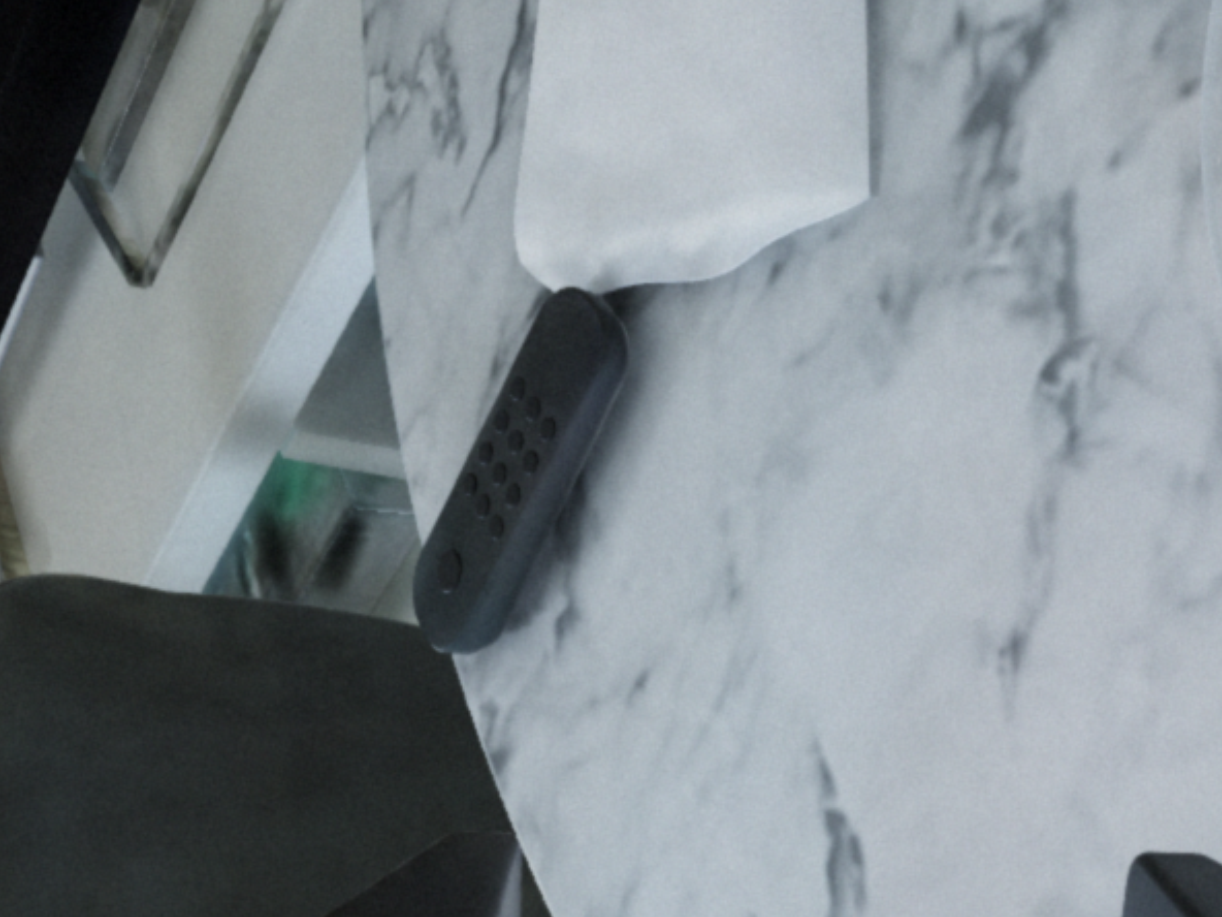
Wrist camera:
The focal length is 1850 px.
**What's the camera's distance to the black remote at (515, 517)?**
About 19.5 inches.

